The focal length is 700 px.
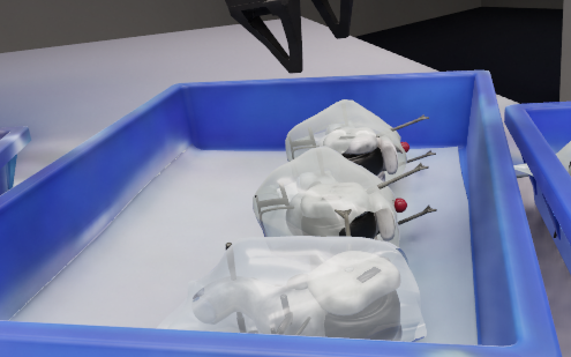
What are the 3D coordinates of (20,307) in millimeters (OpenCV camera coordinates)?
(-197, 96, 516)

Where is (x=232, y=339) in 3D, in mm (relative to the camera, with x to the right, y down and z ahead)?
(-24, 73, 319)

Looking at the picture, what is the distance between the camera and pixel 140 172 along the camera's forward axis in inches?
28.43

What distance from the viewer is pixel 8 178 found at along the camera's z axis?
2.322 ft

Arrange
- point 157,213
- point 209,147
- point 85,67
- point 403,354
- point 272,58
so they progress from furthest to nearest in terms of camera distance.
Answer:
point 85,67 → point 272,58 → point 209,147 → point 157,213 → point 403,354

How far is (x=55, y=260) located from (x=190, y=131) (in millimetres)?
330

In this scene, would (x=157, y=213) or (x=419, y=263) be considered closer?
(x=419, y=263)

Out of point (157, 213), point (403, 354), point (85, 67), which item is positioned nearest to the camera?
point (403, 354)

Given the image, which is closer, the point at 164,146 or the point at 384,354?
the point at 384,354

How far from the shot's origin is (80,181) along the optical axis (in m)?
0.612

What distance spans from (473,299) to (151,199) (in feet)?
1.172

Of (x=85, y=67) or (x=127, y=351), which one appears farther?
(x=85, y=67)

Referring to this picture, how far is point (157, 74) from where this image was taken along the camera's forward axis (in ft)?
4.609

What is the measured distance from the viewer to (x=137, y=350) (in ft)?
1.055

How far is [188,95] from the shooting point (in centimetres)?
85.6

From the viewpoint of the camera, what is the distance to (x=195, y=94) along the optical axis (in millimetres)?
854

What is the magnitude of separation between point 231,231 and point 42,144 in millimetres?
471

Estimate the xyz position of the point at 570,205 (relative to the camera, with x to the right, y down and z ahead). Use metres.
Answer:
(0.171, 0.016, 0.423)

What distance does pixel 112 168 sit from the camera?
66.9 cm

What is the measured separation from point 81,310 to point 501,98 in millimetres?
696

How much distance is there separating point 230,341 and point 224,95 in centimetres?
55.9

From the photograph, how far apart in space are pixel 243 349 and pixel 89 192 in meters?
0.357

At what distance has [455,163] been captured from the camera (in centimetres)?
74.2
